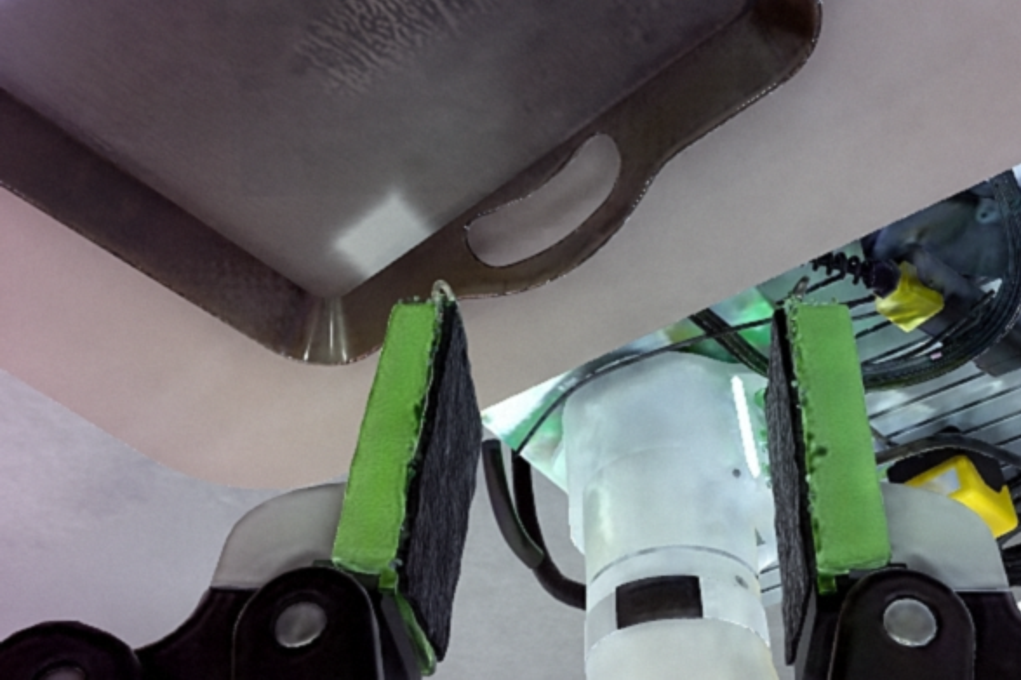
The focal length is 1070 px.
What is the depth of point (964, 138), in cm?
44.9
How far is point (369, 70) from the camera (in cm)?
40.7
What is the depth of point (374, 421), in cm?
11.2
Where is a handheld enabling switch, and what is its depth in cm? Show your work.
Pixel: (900, 294)
Edge pixels: (880, 312), (922, 248)
Apparent span = √((922 − 880)² + (312 − 248)²) = 77 px
Real span ≈ 4.7 cm
Depth = focal length × real span / apparent span = 1070 × 4.7 / 77 = 65.3 cm
